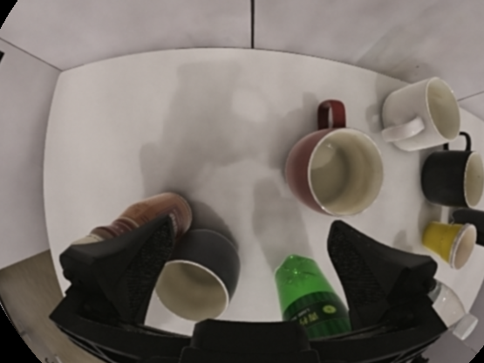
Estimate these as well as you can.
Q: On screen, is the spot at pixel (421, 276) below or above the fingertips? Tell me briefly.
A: The spot at pixel (421, 276) appears below the fingertips in the photo.
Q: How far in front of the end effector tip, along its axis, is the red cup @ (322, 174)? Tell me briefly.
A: About 12.6 cm.
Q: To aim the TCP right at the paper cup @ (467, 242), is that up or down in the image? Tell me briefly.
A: Shift down, then it points at the paper cup @ (467, 242).
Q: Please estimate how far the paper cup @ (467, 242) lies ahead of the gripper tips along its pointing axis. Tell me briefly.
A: Approx. 3.1 cm.
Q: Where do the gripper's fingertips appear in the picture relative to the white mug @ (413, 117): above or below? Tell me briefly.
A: The gripper's fingertips appear below the white mug @ (413, 117) in the picture.
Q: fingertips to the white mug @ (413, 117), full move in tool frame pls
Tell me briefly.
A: That's 19.2 cm to the right, 7.9 cm up and 8.6 cm forward.
